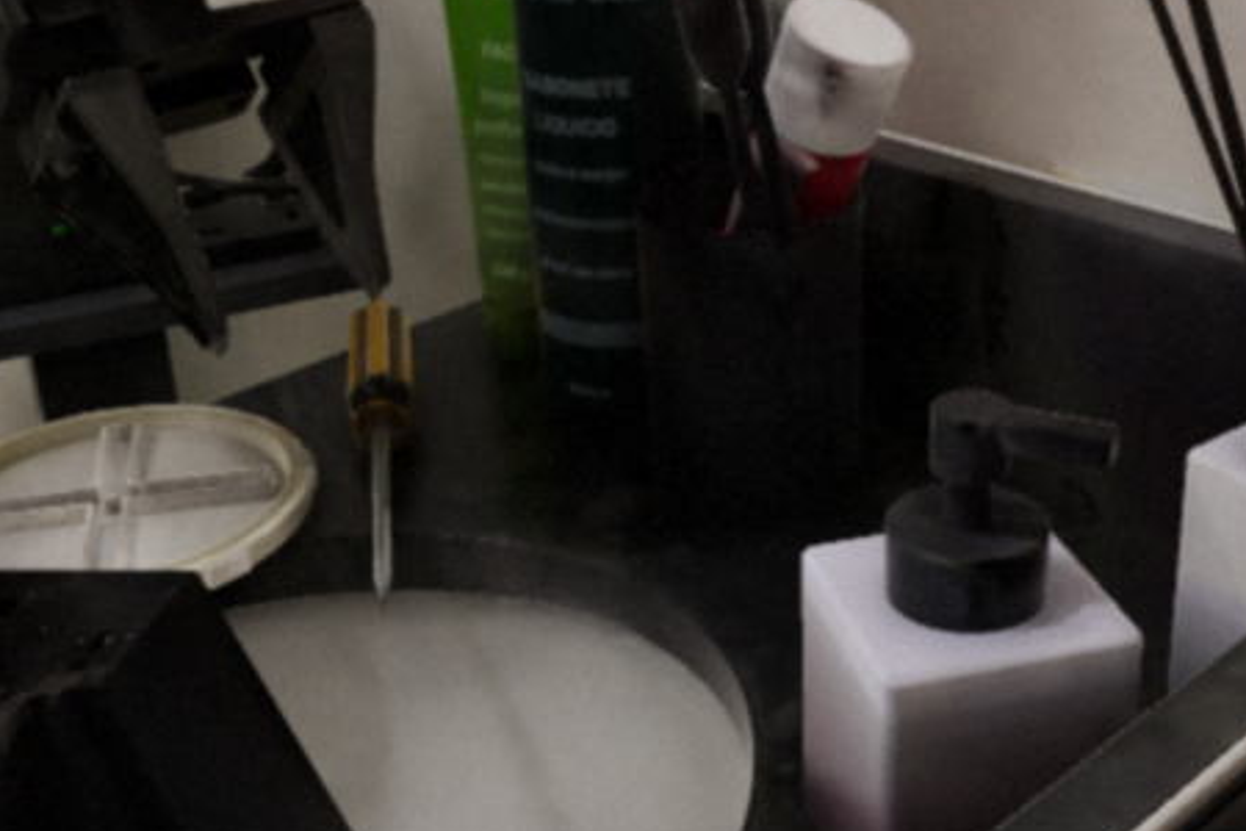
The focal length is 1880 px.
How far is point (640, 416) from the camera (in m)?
0.606
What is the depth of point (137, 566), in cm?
53.6
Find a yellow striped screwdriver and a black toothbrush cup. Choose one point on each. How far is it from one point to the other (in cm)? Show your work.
Yellow striped screwdriver: at (380, 383), depth ≈ 60.0 cm
Black toothbrush cup: at (793, 367), depth ≈ 53.9 cm
Gap across the image ≈ 12.9 cm
Depth gap = 60.0 − 53.9 = 6.1 cm
Straight-line distance = √(gap across the image² + depth gap²) = √(12.9² + 6.1²) = 14.3 cm
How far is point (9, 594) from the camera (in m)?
0.420
